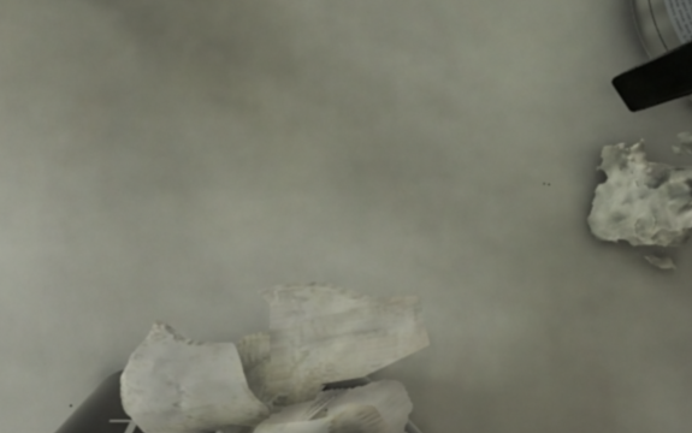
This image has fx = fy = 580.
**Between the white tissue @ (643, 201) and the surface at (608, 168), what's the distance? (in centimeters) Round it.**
Somewhere around 3cm.

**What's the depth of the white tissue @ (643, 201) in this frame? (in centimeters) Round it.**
The camera is 34cm from the white tissue @ (643, 201).

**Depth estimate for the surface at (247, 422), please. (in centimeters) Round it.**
Roughly 13cm.

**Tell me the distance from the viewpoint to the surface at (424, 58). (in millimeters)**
It's about 358mm away.

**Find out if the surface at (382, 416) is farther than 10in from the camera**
No

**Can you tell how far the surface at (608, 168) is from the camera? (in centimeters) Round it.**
37cm.

